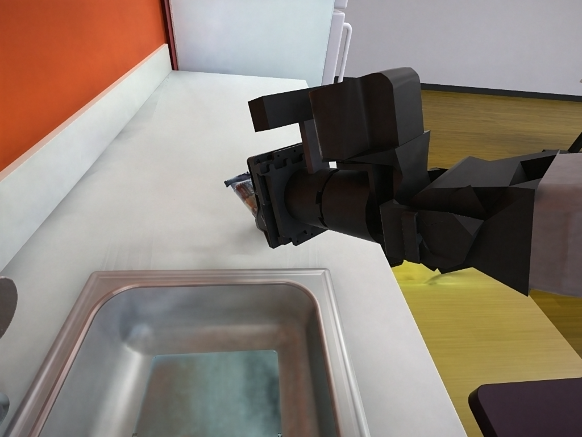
Check which of the spot at (x=317, y=417) and the spot at (x=505, y=315) is farther from the camera.
(A) the spot at (x=505, y=315)
(B) the spot at (x=317, y=417)
A
The spot at (x=205, y=208) is how far from the camera?
(A) 262 millimetres
(B) 574 millimetres
B
The spot at (x=482, y=168) and the spot at (x=466, y=328): which of them is farther from the lens?
(A) the spot at (x=482, y=168)
(B) the spot at (x=466, y=328)
B
Guess how far the spot at (x=406, y=238) is from the lens.
(A) 167 millimetres
(B) 362 millimetres
A
camera to the spot at (x=179, y=83) distance pls
(A) 1152 millimetres
(B) 1758 millimetres
(C) 495 millimetres
(D) 756 millimetres
A
